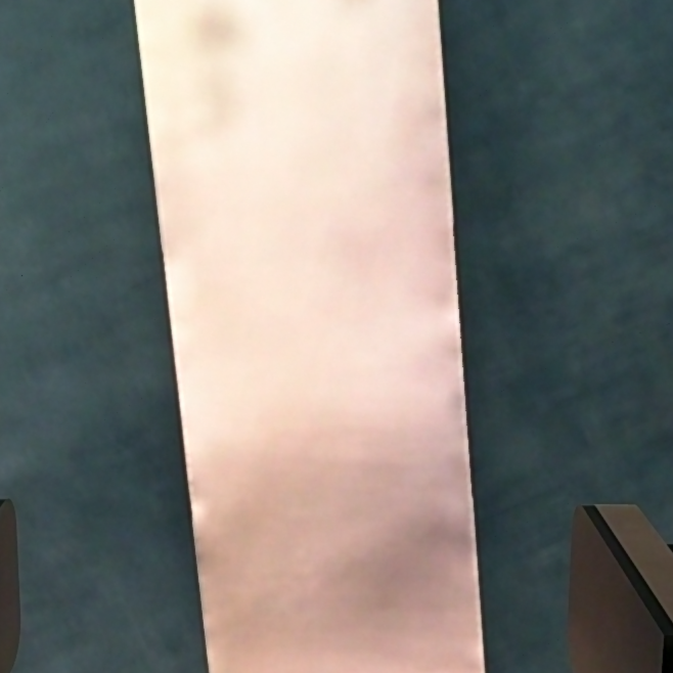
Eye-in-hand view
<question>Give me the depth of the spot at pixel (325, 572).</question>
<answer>That's 17.4 cm.</answer>
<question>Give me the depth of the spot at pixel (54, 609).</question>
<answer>That's 21.8 cm.</answer>
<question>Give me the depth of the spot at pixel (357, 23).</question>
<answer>That's 16.2 cm.</answer>
